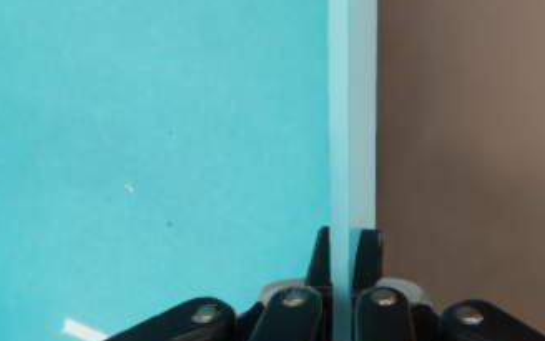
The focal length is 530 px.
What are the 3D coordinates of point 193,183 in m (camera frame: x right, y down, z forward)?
(-0.031, 0.005, 0.248)

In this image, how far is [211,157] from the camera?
0.793 feet

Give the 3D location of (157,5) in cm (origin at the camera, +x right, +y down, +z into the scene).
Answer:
(-4.4, -6.8, 22.9)

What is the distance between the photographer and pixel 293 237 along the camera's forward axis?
0.241 meters

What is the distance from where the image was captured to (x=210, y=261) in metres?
0.258

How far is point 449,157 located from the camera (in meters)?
0.257

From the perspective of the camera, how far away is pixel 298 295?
12.1 cm

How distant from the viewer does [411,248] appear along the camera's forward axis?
0.277 m

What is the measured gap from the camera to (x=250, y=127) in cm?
23.2

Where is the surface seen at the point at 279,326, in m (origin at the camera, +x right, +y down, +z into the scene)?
(0.003, 0.031, 0.112)

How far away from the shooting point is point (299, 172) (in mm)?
230

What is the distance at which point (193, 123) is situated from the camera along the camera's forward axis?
240 mm
